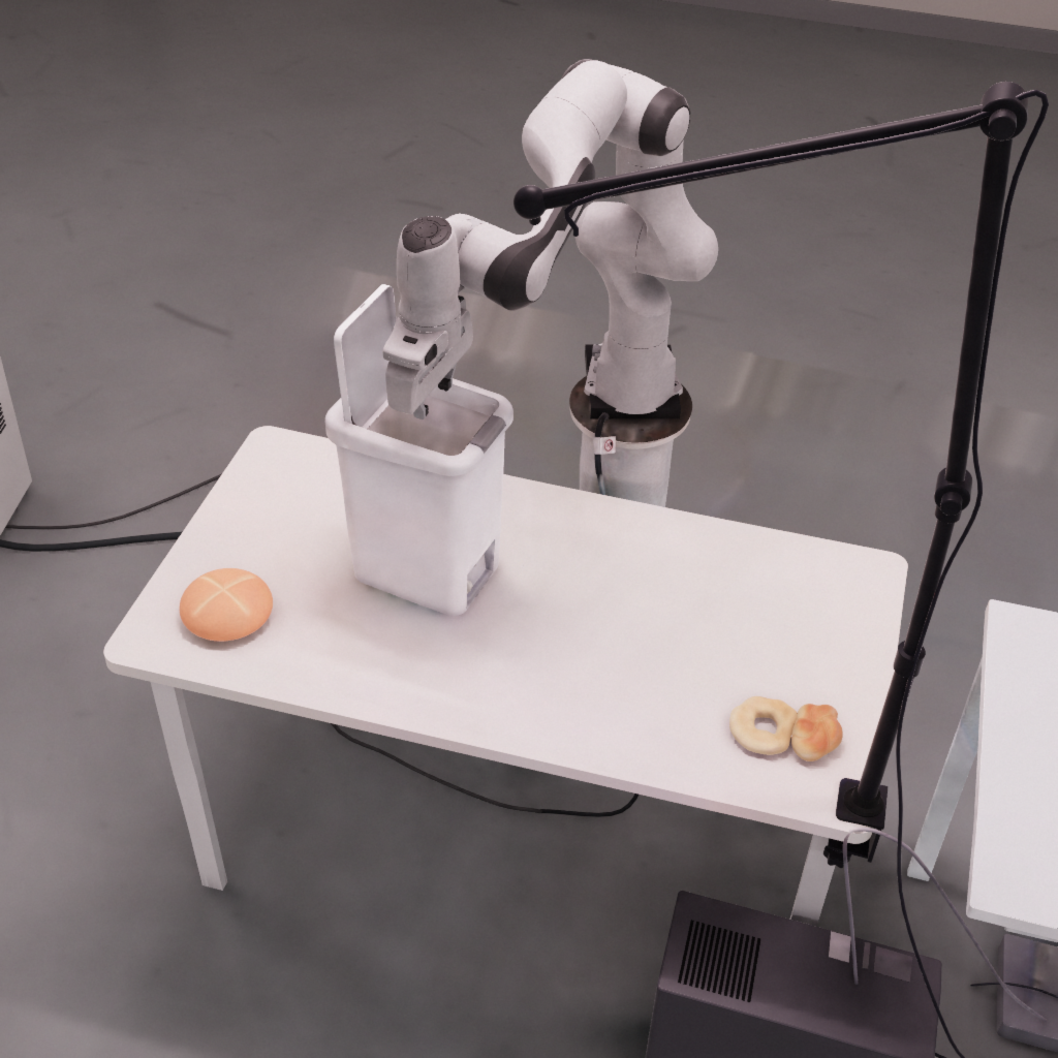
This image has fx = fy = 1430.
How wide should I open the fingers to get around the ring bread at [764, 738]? 0.10 m.
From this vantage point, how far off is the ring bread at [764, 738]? 2.14 m.
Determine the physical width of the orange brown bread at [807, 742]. 0.07 m.
